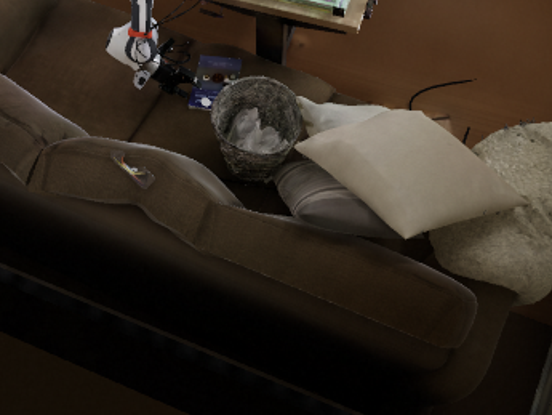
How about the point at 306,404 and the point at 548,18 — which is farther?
the point at 548,18

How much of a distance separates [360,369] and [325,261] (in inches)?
17.05

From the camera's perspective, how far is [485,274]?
212.3cm

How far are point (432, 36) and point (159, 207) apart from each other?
74.12 inches

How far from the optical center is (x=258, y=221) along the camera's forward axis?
6.802 ft

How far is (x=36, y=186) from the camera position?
2.202m

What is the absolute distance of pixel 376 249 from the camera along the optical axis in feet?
6.859

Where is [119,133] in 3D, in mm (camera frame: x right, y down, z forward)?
(-542, -255, 2722)

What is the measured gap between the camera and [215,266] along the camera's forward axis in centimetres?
215.4

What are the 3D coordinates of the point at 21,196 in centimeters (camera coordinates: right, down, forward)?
(-76.5, -3.4, 234.9)

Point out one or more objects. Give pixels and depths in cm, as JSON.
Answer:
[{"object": "cream pillow", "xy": [404, 162], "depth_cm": 207.1}, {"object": "grey striped pillow", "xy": [338, 215], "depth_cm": 202.1}, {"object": "grey wicker basket", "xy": [285, 106], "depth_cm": 252.9}]

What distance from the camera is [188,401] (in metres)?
2.720

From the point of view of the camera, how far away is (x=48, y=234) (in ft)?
8.327

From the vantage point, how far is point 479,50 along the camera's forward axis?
3.493m

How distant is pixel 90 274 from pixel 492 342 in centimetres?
134.0

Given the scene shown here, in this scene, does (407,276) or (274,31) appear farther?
(274,31)

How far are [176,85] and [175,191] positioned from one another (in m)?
0.704

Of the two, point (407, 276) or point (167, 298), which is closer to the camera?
point (407, 276)
